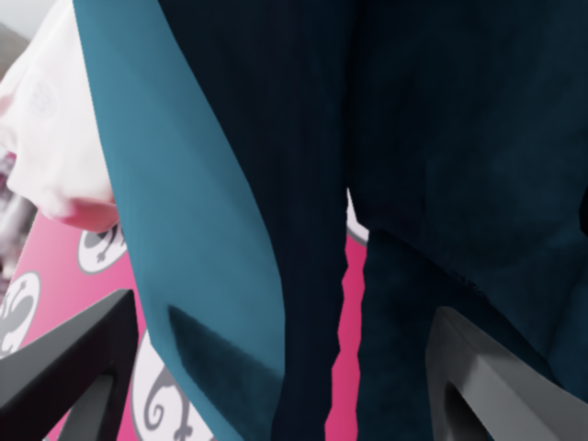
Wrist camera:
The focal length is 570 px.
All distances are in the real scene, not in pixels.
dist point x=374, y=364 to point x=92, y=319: 147 mm
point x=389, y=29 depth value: 252 mm
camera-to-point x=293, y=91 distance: 108 mm
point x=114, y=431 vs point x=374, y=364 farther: Point x=374, y=364
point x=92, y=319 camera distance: 93 mm
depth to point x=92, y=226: 472 mm
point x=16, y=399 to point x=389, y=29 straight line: 226 mm
